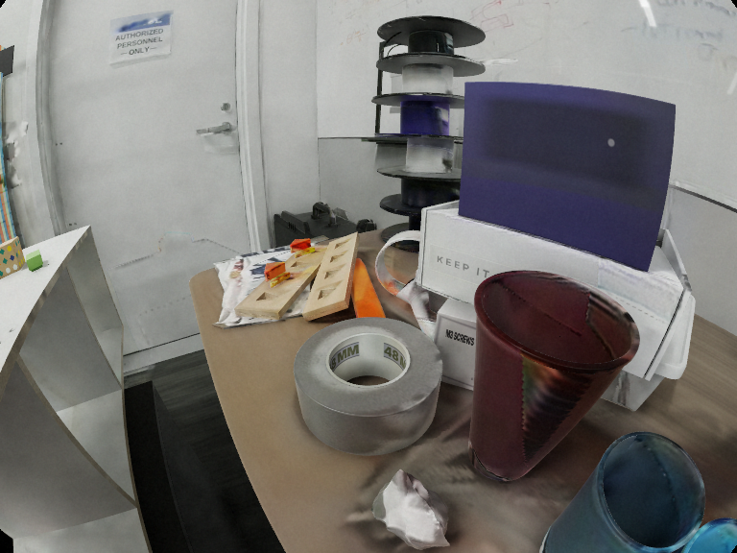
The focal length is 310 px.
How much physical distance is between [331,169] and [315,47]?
0.600 metres

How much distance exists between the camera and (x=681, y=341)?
0.605ft

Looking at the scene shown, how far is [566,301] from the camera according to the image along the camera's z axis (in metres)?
0.171

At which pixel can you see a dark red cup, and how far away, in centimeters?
(519,401), 12.5 centimeters

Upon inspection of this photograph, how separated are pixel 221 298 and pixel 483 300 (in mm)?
365

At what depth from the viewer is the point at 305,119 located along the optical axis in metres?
1.279

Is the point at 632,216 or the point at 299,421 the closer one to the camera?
the point at 632,216

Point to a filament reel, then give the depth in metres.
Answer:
(427, 154), 0.522 metres

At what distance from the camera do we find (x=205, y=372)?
1.306m

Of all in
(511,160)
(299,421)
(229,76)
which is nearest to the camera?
(511,160)

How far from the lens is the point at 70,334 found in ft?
1.313

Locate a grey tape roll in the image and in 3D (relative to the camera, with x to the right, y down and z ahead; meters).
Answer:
(353, 349), at (-0.013, 0.063, 0.263)

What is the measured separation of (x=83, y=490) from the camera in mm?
223

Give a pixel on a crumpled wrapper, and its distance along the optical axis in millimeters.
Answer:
(427,517), 126 millimeters

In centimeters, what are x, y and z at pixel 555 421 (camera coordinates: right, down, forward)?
(9.0, 7.0, 12.1)

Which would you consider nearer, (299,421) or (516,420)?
(516,420)

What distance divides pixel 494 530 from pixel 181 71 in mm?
1598

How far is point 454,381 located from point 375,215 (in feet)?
3.002

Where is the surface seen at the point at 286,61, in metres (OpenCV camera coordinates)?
(-0.357, -0.934, 1.116)

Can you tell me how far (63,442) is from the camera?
20.3 cm

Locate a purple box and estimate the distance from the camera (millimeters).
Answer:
(576, 151), 158 millimeters

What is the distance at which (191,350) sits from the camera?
1.428m
